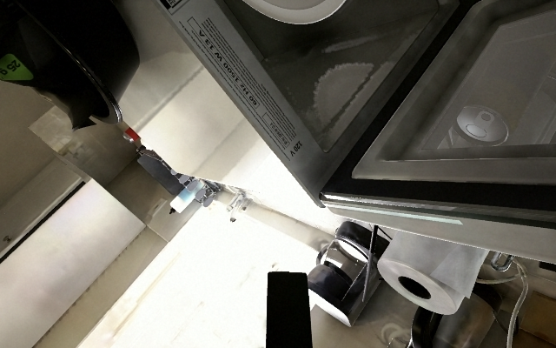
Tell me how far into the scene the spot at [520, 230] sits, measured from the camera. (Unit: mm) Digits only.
186
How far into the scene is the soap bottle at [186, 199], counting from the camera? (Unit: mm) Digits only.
1777
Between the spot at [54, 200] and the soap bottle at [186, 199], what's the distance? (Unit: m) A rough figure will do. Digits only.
0.57
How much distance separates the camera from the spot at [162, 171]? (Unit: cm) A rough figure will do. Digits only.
197
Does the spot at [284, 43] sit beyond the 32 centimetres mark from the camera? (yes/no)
yes
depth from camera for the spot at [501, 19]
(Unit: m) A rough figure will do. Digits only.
0.36
